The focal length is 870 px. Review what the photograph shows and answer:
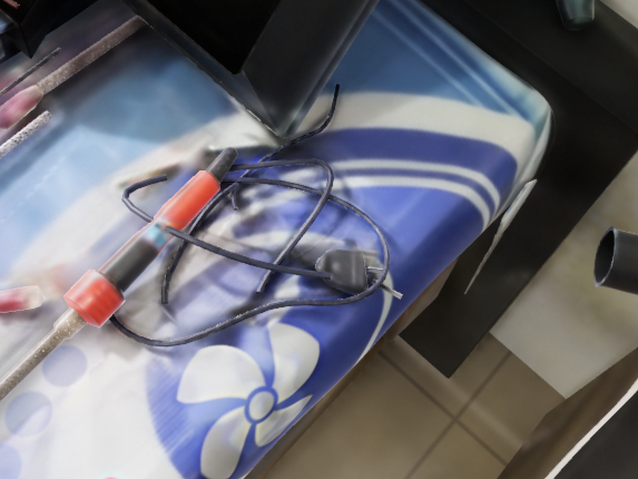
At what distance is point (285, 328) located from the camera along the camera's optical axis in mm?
561

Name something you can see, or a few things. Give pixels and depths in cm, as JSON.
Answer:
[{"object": "red soldering iron", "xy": [117, 276], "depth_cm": 53.8}]

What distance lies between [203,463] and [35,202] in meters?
0.204

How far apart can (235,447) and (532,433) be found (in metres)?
0.777

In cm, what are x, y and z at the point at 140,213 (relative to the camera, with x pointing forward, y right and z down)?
(56.2, -11.2, -1.7)

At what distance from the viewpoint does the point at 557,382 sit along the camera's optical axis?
125.1 cm

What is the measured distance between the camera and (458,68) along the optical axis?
0.669m

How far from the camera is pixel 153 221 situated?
557 mm

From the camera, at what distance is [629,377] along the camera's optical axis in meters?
0.869

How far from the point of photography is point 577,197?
2.478 feet

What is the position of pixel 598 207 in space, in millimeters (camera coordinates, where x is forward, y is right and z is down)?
(909, 298, -34)

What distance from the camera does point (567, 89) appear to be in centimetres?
67.1

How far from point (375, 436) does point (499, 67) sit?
0.687m

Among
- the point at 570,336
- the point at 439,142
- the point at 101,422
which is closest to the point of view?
the point at 101,422

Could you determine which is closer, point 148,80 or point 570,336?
point 148,80

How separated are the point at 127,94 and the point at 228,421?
0.246 meters

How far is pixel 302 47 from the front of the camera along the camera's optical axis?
57.1 centimetres

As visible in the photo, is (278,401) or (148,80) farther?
(148,80)
